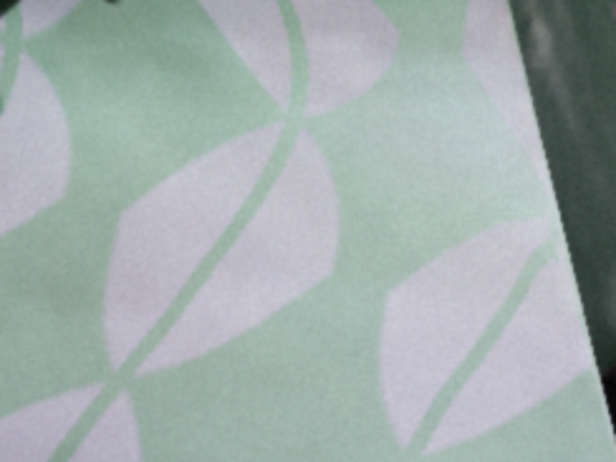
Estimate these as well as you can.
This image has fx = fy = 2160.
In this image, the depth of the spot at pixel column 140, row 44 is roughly 12.1 cm.
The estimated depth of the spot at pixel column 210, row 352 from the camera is 10.8 cm.
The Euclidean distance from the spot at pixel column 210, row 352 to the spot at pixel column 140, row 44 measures 2.2 cm.
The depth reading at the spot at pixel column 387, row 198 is 11.7 cm.
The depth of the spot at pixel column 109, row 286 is 10.9 cm.
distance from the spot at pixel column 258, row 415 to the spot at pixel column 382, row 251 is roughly 1.3 cm
